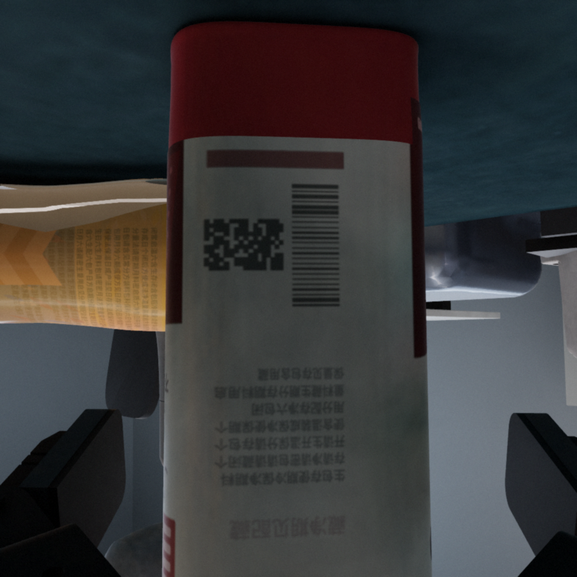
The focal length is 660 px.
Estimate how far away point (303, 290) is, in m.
0.138
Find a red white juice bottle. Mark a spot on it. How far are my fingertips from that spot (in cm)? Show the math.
Where the fingertips would meet: pixel (313, 439), depth ≈ 15.2 cm
Red white juice bottle: pixel (249, 214), depth ≈ 13.8 cm
Forward = object depth − fingertip depth = 13.8 − 15.2 = -1.4 cm
Right of the fingertips ≈ -1.4 cm
Down from the fingertips ≈ -5.0 cm
Total distance = √(forward² + right² + down²) = √((-1.4)² + (-1.4)² + (-5.0)²) = 5.4 cm
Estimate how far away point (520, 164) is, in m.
0.269
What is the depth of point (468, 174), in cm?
28.5
